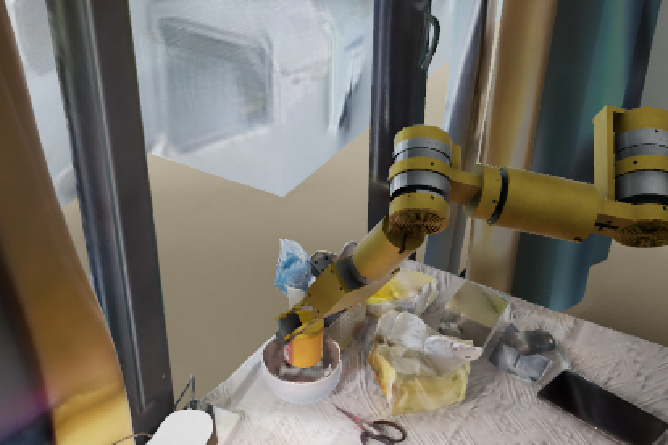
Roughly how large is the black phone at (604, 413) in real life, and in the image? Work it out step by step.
Real size ≈ 16.7 cm
Edge pixels: (548, 383), (658, 442)
Size in the image = √((658 - 548)² + (442 - 383)²) = 125 px
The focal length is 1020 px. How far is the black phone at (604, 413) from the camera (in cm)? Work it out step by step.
Depth = focal length · real size / size in the image = 1020 · 16.7 / 125 = 136.3 cm
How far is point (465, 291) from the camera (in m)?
1.529
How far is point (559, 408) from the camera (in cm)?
141.3
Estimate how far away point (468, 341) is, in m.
1.479
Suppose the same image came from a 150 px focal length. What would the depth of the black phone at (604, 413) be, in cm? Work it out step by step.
Depth = focal length · real size / size in the image = 150 · 16.7 / 125 = 20.0 cm
